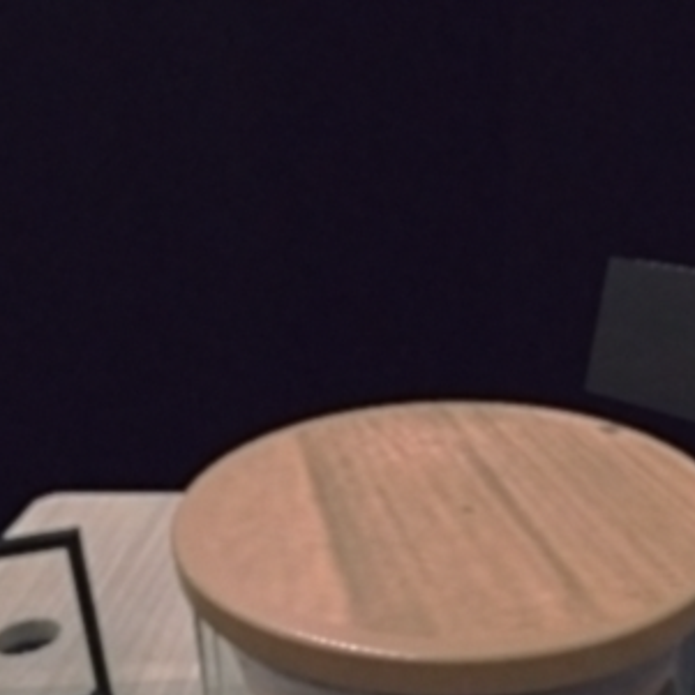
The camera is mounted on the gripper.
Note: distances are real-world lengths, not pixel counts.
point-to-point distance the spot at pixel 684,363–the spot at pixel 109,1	150 centimeters
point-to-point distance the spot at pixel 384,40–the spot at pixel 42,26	52 centimeters
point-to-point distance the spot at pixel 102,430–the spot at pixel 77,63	62 centimeters
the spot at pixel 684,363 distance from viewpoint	14 centimeters
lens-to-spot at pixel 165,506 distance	91 centimeters
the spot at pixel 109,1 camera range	148 centimeters
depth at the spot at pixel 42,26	151 centimeters
